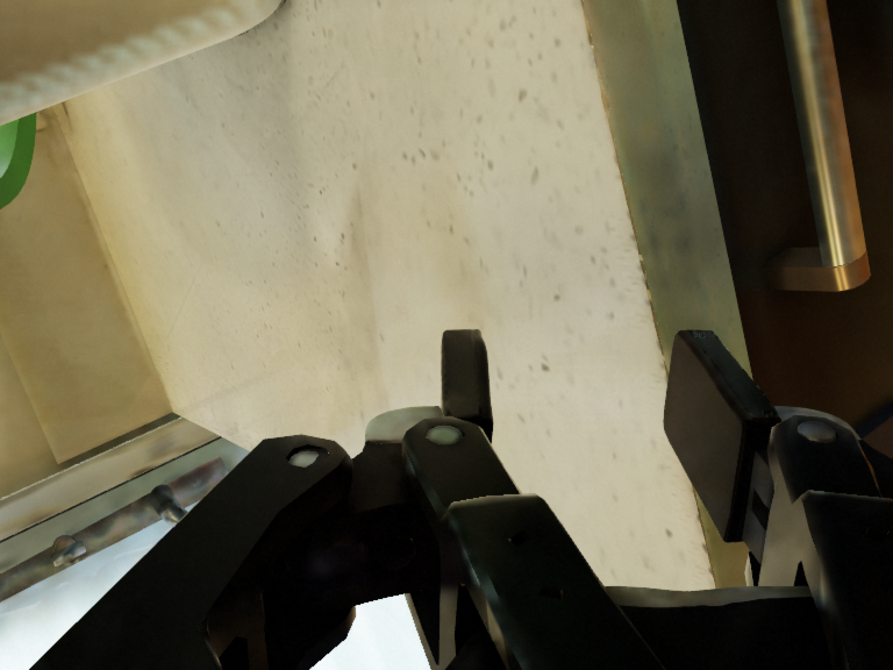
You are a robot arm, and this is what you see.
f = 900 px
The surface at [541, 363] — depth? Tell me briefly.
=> 31.2 centimetres.
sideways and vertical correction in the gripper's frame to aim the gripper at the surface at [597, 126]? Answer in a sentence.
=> Shift 2.1 centimetres right and 2.8 centimetres up.
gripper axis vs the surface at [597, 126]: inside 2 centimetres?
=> no
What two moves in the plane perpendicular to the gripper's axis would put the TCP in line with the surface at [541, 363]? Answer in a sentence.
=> Shift 1.4 centimetres right and 6.0 centimetres down.
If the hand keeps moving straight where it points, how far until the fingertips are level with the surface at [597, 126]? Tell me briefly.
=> Estimated 9.4 centimetres.
